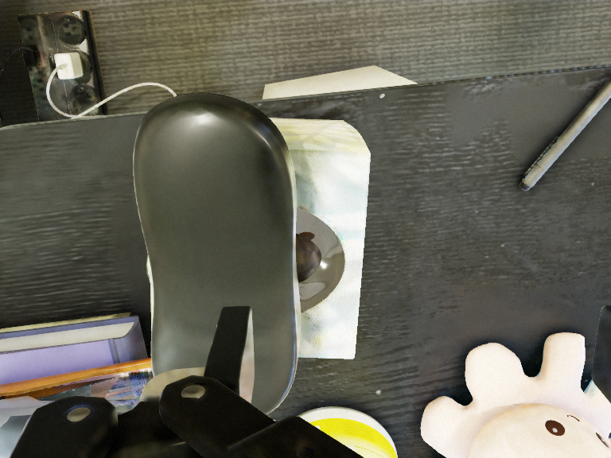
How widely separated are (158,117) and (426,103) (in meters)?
0.22

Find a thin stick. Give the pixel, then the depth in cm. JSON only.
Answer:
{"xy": [580, 120], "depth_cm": 43.3}

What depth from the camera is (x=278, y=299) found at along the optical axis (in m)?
0.29

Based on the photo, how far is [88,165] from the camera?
44.3cm

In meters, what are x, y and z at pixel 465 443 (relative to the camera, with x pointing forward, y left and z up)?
(0.477, -0.121, -0.162)

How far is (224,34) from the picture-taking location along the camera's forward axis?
1.11 m

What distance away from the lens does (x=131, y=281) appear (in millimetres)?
471

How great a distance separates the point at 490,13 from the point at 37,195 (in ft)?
2.99

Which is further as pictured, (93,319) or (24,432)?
(93,319)

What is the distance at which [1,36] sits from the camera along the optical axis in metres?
1.10

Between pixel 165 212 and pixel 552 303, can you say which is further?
pixel 552 303

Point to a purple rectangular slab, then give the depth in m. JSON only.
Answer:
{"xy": [76, 354], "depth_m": 0.430}

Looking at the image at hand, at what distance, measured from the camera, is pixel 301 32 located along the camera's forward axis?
1112 millimetres

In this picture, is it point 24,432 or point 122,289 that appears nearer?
point 24,432

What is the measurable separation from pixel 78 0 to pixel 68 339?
32.50 inches

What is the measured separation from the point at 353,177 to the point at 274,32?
0.86m

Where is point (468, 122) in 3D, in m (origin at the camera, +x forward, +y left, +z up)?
(0.440, -0.114, 0.075)

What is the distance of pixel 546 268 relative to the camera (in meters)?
0.47

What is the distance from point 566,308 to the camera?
1.594 ft
